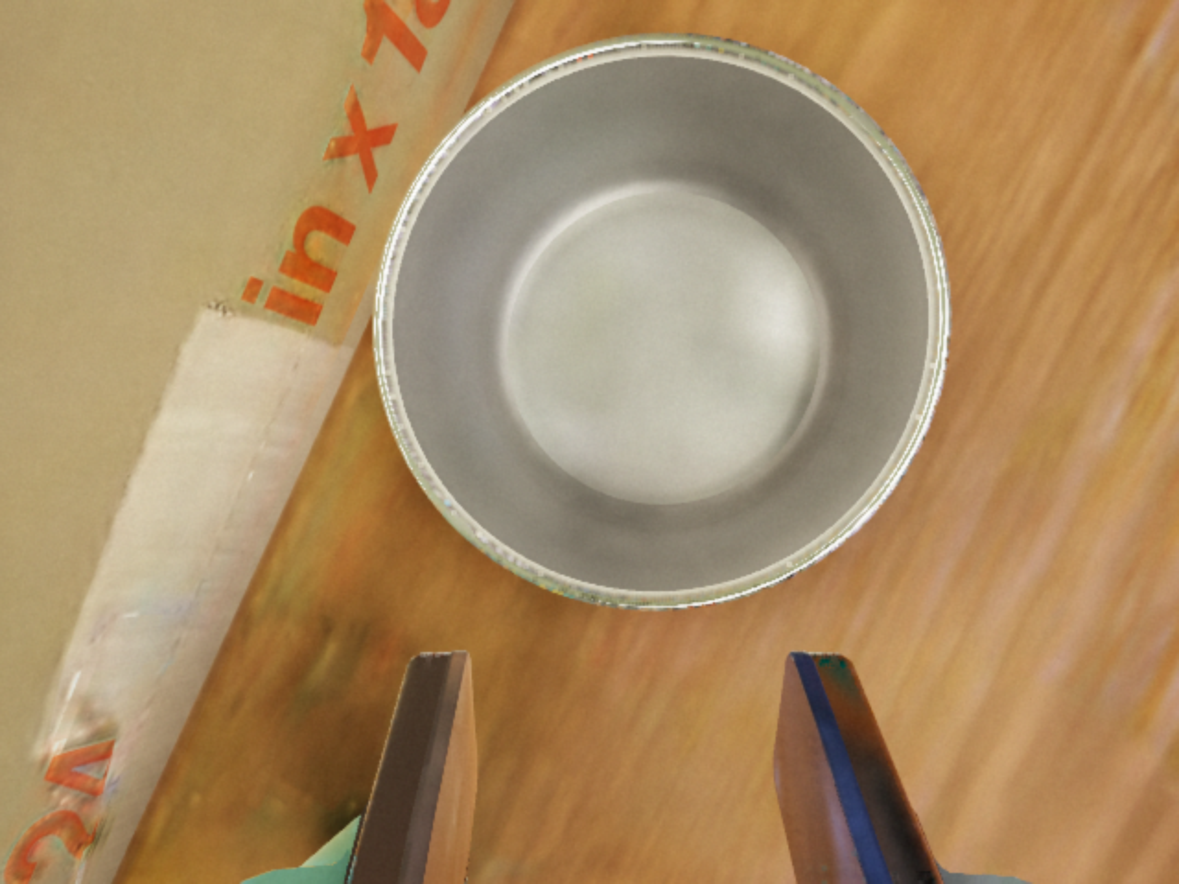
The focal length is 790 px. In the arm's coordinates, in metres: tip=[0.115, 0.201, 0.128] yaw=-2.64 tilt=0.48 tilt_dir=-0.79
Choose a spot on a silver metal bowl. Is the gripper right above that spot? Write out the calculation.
Silver metal bowl: at (645, 231)
Spot straight below the gripper: (656, 602)
Error right in the image ≈ -0.006 m
Error up in the image ≈ 0.089 m
Image right, in the arm's axes = (cos(yaw), sin(yaw)) = (cos(-2.64), sin(-2.64)) = (-0.877, -0.481)
Image up, in the arm's axes = (-sin(yaw), cos(yaw)) = (0.481, -0.877)
Move = error right × image right + error up × image up = -0.006 × (-0.877, -0.481) + 0.089 × (0.481, -0.877) = (0.048, -0.075) m
Goal = tip + move = (0.115, 0.201) + (0.048, -0.075) = (0.163, 0.126) m
Distance to move = √(0.048² + (-0.075)²) = 0.089 m
Lined up (within 0.02 m)? 0.089 ≥ 0.02, so no
